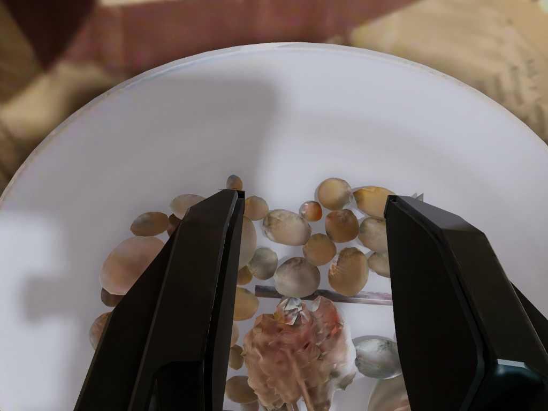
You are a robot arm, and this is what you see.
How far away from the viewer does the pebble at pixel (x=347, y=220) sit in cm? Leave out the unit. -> 14
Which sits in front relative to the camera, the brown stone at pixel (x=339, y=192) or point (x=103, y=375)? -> point (x=103, y=375)
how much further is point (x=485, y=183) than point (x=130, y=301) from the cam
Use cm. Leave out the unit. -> 5
